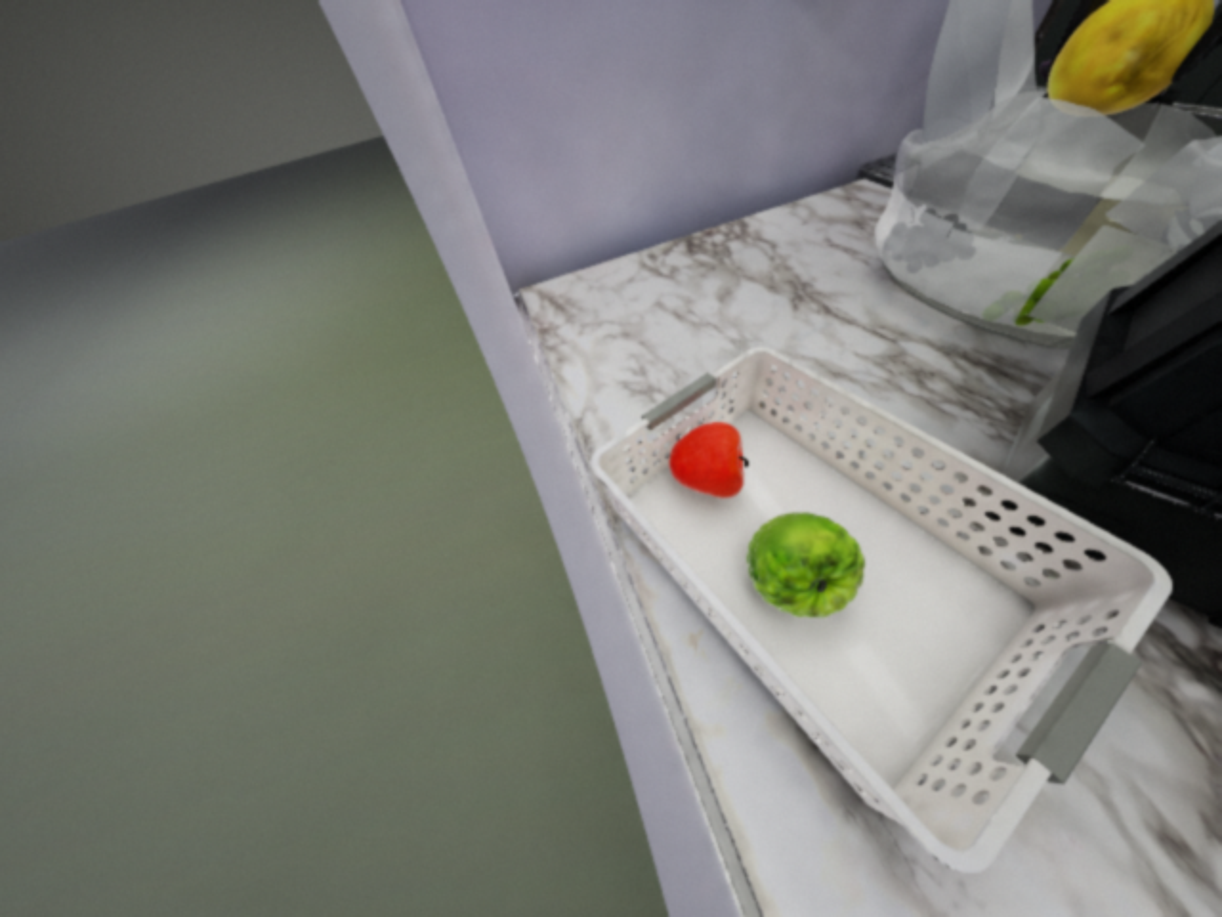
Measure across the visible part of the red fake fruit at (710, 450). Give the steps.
True span: about 6.1 cm
Edge pixels: (702, 492), (716, 422)
Span in the image = sqrt((716 - 702)^2 + (492 - 422)^2) = 71 px
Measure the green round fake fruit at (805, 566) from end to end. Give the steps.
True span: about 7.2 cm
Edge pixels: (805, 511), (805, 617)
Span in the image = 617 - 511 = 106 px
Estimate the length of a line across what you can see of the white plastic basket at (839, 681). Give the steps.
True span: about 21.4 cm
Edge pixels: (769, 691), (963, 452)
Span in the image = sqrt((963 - 769)^2 + (691 - 452)^2) = 308 px
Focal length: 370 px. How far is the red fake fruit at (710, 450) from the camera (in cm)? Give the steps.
Distance = focal length * true span / span in the image = 370 * 6.1 / 71 = 31.8 cm
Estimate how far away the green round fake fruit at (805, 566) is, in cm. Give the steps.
Distance = focal length * true span / span in the image = 370 * 7.2 / 106 = 25.1 cm
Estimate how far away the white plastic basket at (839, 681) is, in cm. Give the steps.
Distance = focal length * true span / span in the image = 370 * 21.4 / 308 = 25.7 cm
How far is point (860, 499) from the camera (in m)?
0.333
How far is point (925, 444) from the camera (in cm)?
27.1
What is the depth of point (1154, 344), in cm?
20.9
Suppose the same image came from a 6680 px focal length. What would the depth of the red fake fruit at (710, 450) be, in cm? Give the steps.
Distance = focal length * true span / span in the image = 6680 * 6.1 / 71 = 573.9 cm
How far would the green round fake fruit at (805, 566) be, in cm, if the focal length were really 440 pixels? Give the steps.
Distance = focal length * true span / span in the image = 440 * 7.2 / 106 = 29.9 cm
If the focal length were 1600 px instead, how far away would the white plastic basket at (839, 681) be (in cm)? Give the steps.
Distance = focal length * true span / span in the image = 1600 * 21.4 / 308 = 111.2 cm
